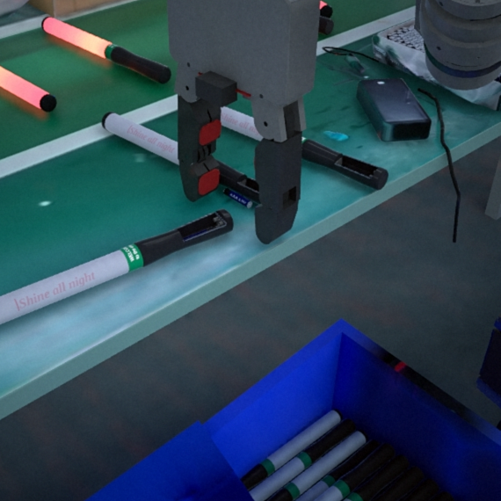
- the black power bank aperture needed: 8.2 cm
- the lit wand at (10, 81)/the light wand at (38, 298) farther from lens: the lit wand
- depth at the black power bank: 109.2 cm
